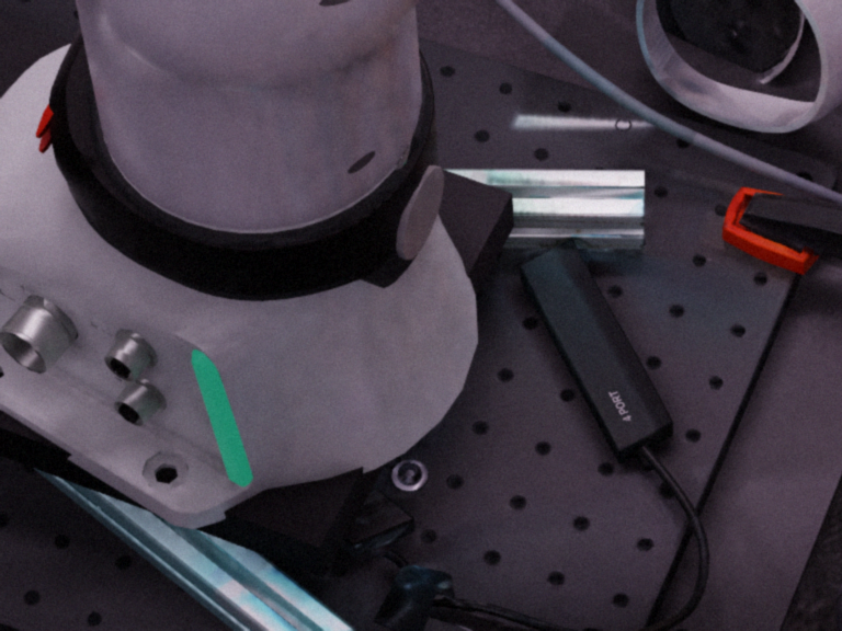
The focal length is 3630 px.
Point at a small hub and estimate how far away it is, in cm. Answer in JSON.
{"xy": [623, 414], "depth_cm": 136.5}
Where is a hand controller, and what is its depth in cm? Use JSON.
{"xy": [838, 37], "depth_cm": 140.6}
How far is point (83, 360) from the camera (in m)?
1.314
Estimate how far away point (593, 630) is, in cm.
125.1
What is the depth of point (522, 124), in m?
1.454
